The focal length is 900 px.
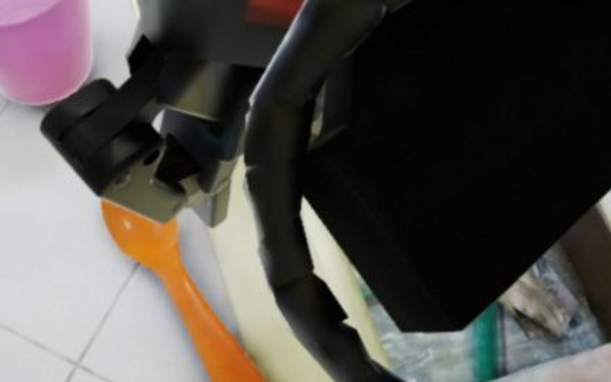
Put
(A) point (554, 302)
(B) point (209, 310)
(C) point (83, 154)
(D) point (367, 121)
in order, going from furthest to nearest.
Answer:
(A) point (554, 302) > (B) point (209, 310) > (C) point (83, 154) > (D) point (367, 121)

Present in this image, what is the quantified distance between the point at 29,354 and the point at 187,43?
0.819 ft

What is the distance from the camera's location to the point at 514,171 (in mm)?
147

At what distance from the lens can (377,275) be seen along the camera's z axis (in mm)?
150

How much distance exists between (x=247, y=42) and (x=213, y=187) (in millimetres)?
92

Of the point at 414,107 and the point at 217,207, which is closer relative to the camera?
the point at 414,107

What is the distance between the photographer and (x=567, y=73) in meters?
0.155

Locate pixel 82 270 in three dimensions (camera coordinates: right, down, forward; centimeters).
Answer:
(-10.9, 3.9, 42.9)

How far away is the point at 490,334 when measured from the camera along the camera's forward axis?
0.620 meters

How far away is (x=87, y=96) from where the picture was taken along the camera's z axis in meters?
0.235

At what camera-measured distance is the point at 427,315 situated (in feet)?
0.474

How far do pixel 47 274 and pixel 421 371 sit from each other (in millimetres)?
286

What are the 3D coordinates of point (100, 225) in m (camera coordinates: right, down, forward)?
(-0.102, 0.017, 0.440)

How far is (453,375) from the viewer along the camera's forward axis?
61.2 centimetres

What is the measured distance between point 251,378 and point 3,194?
0.521ft

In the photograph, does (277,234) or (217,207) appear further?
(217,207)

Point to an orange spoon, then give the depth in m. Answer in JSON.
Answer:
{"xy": [231, 381], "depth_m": 0.400}

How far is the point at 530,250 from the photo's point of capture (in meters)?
0.146
